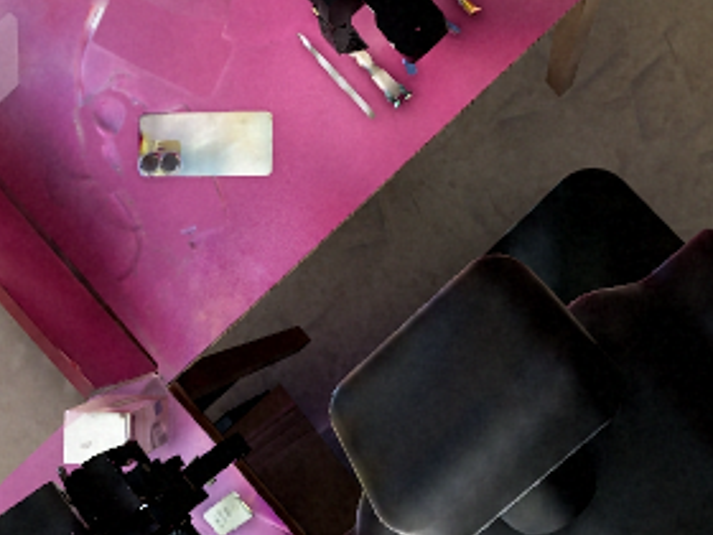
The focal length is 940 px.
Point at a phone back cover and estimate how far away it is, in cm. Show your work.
Position in the image: (179, 131)
Edges: (137, 143), (272, 143)
Apparent size = 272 - 137 = 135 px
Physical size ≈ 16.6 cm
Distance = focal length · physical size / apparent size = 940 · 16.6 / 135 = 115.6 cm
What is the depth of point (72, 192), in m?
1.148
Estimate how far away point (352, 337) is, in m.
1.870
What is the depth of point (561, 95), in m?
1.783
